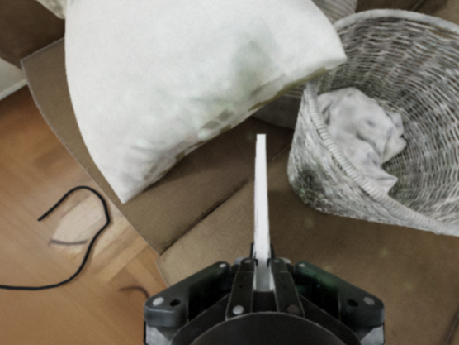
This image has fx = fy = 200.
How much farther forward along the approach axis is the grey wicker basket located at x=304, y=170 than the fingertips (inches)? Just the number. 3.8
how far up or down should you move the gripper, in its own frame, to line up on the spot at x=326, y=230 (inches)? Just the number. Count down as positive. 1.9
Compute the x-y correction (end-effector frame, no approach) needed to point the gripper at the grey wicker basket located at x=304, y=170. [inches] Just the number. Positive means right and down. (2.6, -3.2)
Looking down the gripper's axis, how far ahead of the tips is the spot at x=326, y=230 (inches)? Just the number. 9.0
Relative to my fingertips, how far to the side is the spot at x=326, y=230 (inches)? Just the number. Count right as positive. 5.6
